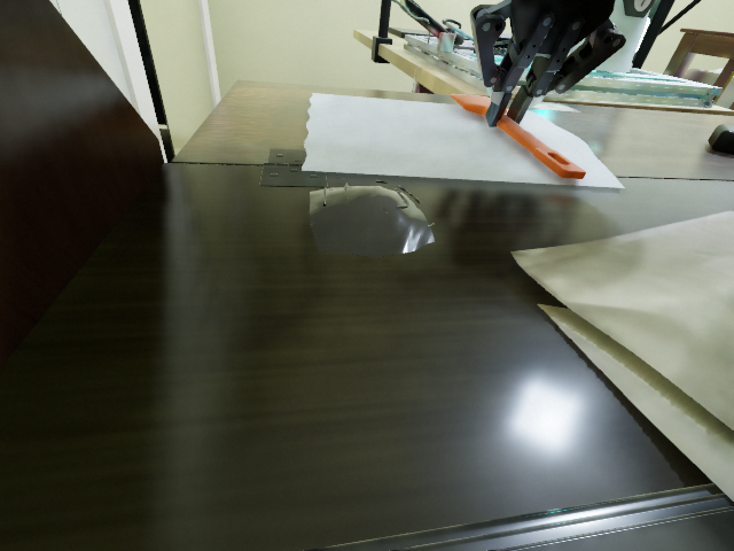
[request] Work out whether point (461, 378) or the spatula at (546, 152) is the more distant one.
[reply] spatula at (546, 152)
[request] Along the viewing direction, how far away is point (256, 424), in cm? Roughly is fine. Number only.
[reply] 10
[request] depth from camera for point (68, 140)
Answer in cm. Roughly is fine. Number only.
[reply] 14
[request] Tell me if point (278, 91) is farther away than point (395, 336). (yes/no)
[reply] Yes.
